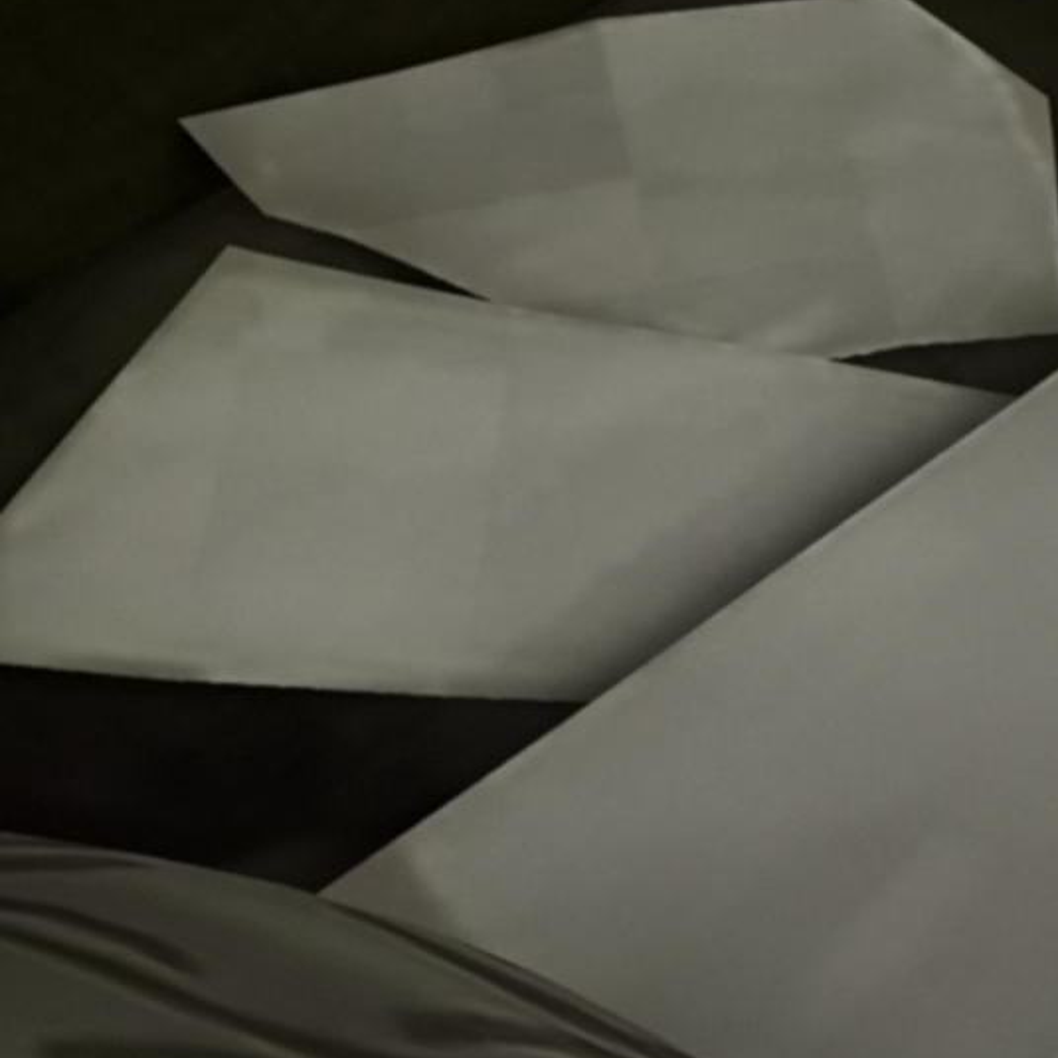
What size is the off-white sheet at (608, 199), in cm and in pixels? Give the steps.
Physical span ≈ 22.5 cm
Edges: (315, 229), (1053, 155)
Span in pixels = √((1053 - 315)² + (229 - 155)²) = 742 px
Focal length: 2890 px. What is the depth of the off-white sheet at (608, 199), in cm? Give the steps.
Depth = focal length · physical span / span in pixels = 2890 · 22.5 / 742 = 87.6 cm
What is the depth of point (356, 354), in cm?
83.5
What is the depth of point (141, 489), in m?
0.802
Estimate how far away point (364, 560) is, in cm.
79.0
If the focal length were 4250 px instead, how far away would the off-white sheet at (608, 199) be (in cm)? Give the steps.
Depth = focal length · physical span / span in pixels = 4250 · 22.5 / 742 = 128.9 cm
